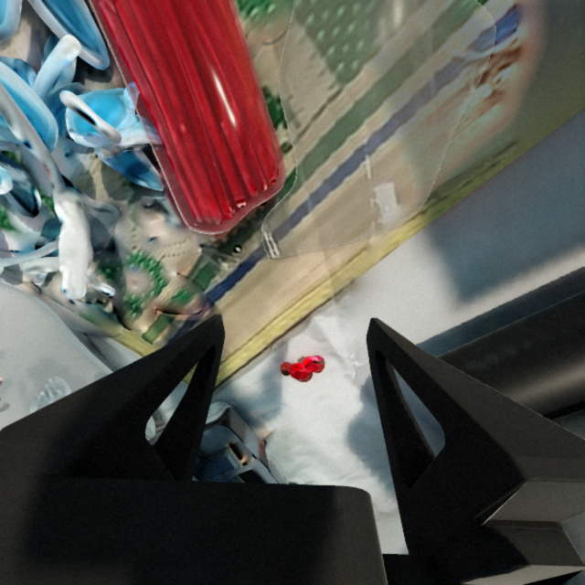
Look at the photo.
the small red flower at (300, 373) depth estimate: 256 mm
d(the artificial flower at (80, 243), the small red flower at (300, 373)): 206 mm
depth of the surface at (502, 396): 60 mm
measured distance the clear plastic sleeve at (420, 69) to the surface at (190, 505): 224 mm
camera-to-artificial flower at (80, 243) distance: 153 mm
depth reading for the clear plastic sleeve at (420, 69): 152 mm
